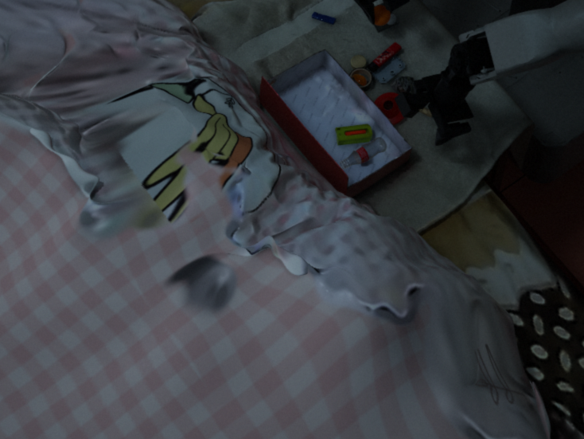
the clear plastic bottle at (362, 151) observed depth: 2.4 m
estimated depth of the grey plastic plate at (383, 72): 2.6 m
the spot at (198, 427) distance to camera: 2.1 m
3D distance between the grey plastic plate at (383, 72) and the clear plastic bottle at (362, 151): 0.2 m
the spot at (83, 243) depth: 2.2 m
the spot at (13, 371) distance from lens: 2.2 m
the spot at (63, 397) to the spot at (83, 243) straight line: 0.3 m
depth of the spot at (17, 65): 2.4 m
